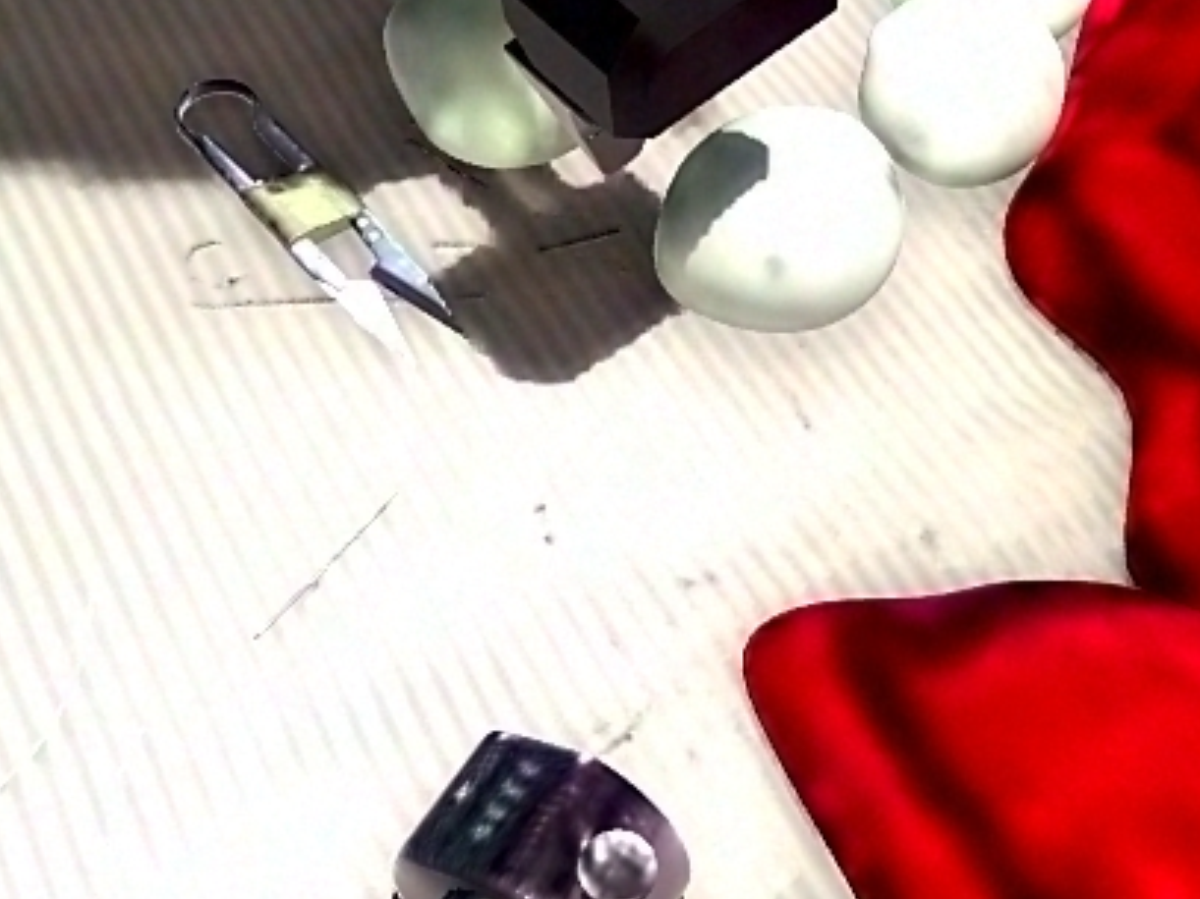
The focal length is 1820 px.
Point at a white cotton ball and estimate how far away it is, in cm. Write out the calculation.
Position in the image: (835, 234)
Edges: (658, 219), (905, 219)
Size in pixels = 905 - 658 = 247 px
Physical size: about 5.9 cm
Distance = focal length * physical size / size in pixels = 1820 * 5.9 / 247 = 43.5 cm
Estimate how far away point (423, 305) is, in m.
0.436
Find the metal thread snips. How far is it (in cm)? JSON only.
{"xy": [311, 210], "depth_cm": 44.7}
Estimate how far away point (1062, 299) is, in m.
0.462
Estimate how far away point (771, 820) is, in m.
0.372
